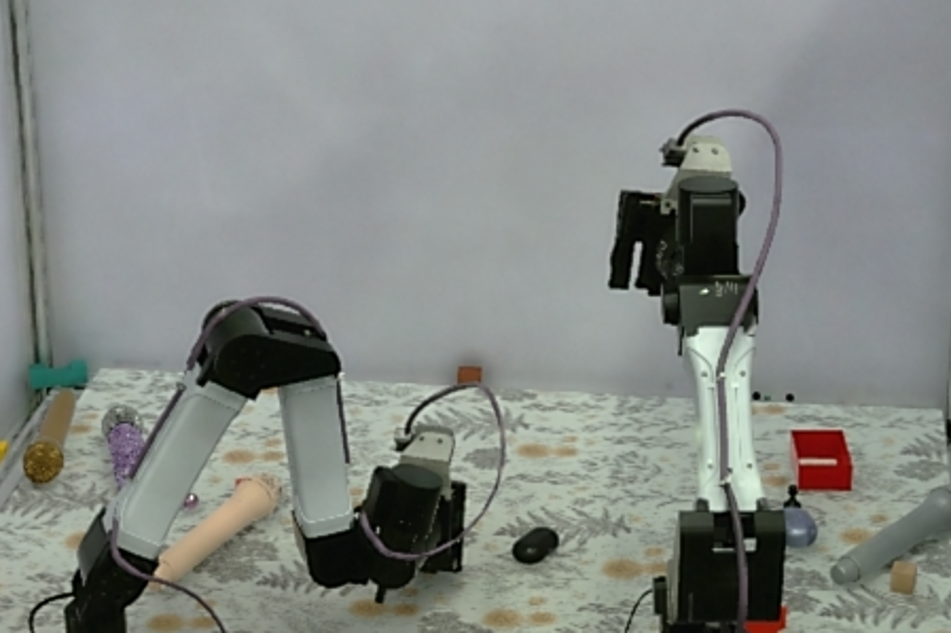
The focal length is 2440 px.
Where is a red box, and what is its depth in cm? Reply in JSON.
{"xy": [812, 466], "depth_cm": 286.8}
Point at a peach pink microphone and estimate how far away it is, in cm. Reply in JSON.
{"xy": [198, 545], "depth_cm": 270.4}
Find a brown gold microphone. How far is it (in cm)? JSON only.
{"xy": [49, 447], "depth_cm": 290.8}
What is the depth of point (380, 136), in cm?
311.4
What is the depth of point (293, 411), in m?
2.429
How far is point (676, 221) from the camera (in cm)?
235.3
